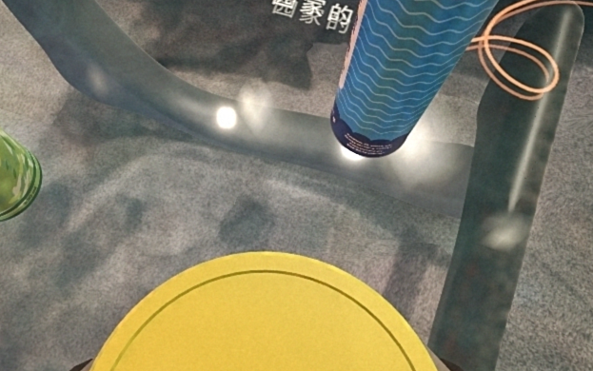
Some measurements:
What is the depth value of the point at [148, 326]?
Its depth is about 0.08 metres.
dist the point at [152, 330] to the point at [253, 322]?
Best guess: 0.02 metres.
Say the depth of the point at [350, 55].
That's 0.29 metres.
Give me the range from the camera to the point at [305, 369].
Its depth is about 0.08 metres.
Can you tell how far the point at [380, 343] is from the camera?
About 0.08 metres.
